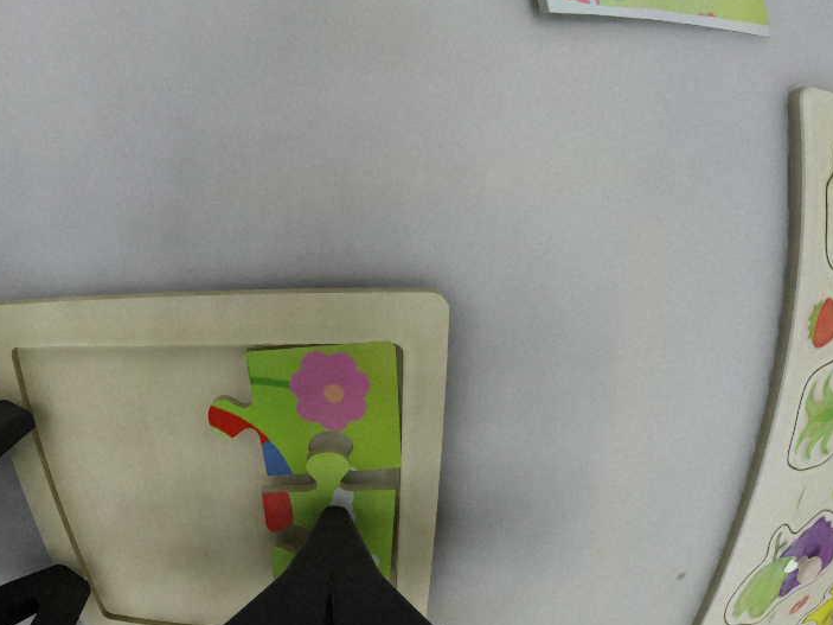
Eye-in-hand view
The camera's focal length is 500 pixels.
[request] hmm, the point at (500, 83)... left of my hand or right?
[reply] right
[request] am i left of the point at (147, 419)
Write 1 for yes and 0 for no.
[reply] 0
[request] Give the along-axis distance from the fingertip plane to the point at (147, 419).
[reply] roughly 0.005 meters
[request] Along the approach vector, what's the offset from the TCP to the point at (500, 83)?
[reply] roughly 0.011 meters
